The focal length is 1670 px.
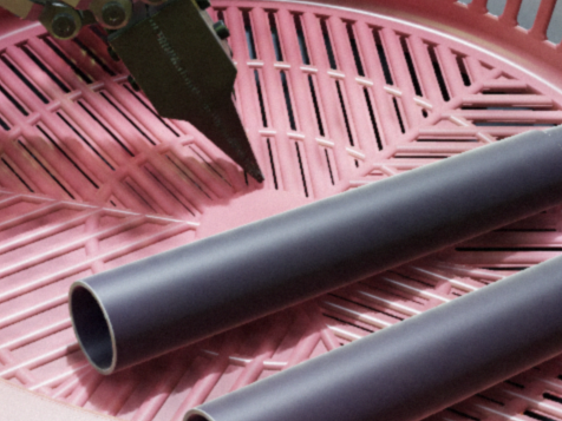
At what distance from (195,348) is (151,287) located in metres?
0.027

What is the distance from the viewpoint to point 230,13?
53.7 cm

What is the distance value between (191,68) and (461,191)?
3.10 inches

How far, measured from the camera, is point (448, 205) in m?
0.439

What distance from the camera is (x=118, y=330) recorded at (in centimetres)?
39.0

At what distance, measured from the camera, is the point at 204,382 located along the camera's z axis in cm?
40.6

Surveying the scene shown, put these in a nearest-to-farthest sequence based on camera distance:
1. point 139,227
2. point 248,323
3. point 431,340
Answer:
1. point 431,340
2. point 248,323
3. point 139,227

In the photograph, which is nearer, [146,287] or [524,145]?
[146,287]

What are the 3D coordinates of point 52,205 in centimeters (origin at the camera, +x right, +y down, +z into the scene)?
(-6.2, -0.1, 45.3)

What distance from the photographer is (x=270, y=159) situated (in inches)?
19.35

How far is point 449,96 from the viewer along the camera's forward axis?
1.689 feet

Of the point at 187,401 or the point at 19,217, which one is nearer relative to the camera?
the point at 187,401

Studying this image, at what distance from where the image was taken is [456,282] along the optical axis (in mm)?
445

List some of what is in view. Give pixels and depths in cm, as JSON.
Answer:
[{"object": "dark tube", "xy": [262, 261], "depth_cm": 41.1}]

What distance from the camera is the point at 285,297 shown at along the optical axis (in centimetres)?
41.6

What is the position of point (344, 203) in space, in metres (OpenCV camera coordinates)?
(0.016, -0.002, 0.429)

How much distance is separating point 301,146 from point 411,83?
51 millimetres

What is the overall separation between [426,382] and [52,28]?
13.5cm
